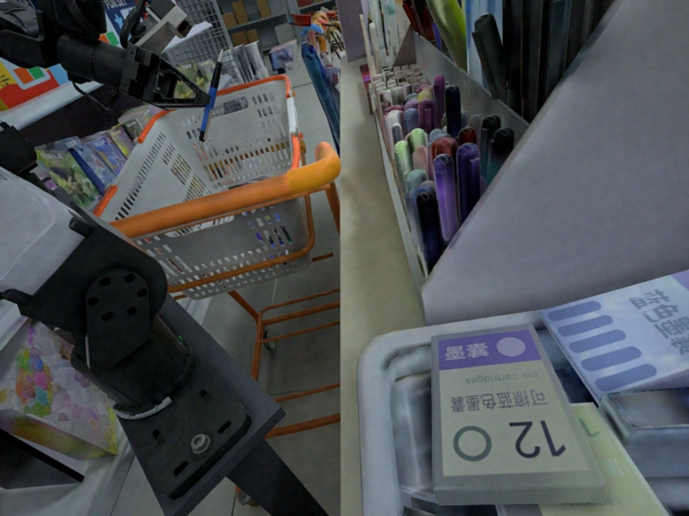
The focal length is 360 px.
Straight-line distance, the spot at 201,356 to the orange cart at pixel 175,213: 14.4 cm.
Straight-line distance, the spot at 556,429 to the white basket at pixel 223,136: 93.5 cm.
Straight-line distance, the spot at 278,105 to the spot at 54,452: 119.7 cm.
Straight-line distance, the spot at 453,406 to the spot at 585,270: 11.1 cm.
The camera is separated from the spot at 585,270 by 20.3 cm.
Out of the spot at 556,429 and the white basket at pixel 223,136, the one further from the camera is the white basket at pixel 223,136.
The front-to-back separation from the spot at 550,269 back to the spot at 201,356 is 12.5 cm.
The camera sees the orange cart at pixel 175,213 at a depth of 36.1 cm.
